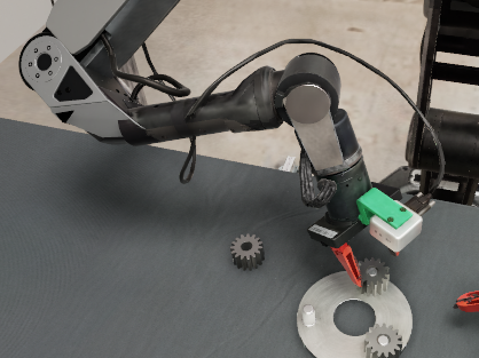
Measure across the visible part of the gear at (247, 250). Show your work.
Physical span: about 4.5 cm
Endpoints: (245, 237), (250, 270)
Apparent span = sqrt((250 - 245)^2 + (270 - 237)^2) = 33 px
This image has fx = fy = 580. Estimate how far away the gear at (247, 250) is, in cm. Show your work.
Distance = focal length * physical span / apparent span = 580 * 4.5 / 33 = 79.1 cm
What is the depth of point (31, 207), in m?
0.848
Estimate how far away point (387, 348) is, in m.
0.638
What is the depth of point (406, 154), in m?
1.147
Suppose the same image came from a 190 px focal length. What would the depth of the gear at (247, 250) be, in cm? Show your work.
Distance = focal length * physical span / apparent span = 190 * 4.5 / 33 = 25.9 cm
